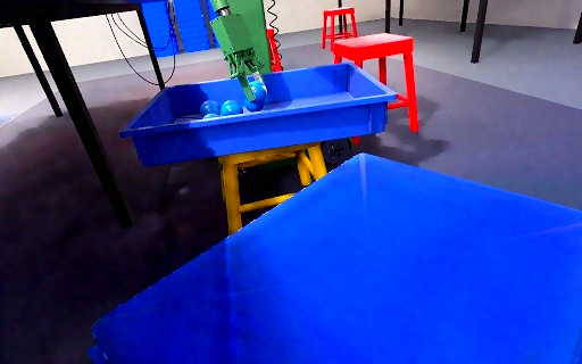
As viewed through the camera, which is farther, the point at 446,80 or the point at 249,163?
the point at 446,80

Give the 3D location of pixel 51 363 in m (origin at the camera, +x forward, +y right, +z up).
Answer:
(0.759, -0.545, -0.413)

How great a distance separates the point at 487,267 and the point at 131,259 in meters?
0.98

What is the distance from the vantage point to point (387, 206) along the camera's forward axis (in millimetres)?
555

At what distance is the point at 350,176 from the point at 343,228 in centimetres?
16.2

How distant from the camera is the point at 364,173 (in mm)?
660

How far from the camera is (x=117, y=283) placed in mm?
959

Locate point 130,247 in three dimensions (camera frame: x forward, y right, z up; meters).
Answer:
(1.101, -0.531, -0.216)

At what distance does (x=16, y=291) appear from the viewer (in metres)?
0.98

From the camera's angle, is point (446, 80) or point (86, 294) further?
point (446, 80)

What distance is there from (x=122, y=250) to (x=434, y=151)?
1.27 m

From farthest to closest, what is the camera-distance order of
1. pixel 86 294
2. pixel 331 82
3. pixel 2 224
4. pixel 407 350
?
pixel 2 224 > pixel 331 82 > pixel 86 294 > pixel 407 350

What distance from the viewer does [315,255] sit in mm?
474

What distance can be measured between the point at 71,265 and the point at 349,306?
3.343 feet

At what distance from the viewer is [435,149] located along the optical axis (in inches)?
57.27

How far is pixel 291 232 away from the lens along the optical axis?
0.53 m

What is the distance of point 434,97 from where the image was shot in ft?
6.78
